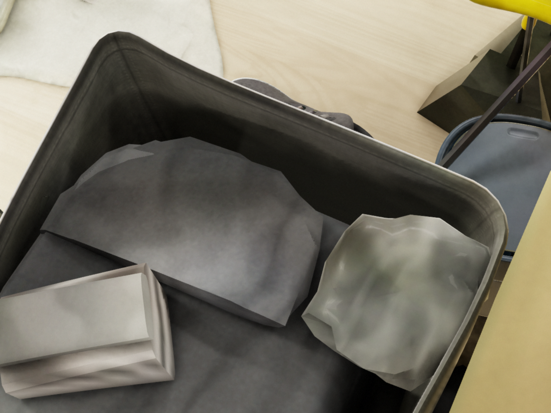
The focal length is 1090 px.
Q: i need the depth for the yellow-handled utensil located at column 523, row 75
Answer in millimetres.
A: The yellow-handled utensil located at column 523, row 75 appears at a camera distance of 865 mm.
Q: The spot at pixel column 434, row 304: less than 2000 mm from camera?
A: Yep
Q: Could you estimate how far the spot at pixel column 140, row 170 is from the camera in millimetres?
A: From the viewpoint of this photo, the spot at pixel column 140, row 170 is 747 mm away.
Q: Please tell me the depth of the pale rectangular block located at column 98, row 306 as seen from the camera. Answer in millimetres.
A: In this image, the depth of the pale rectangular block located at column 98, row 306 is roughly 647 mm.
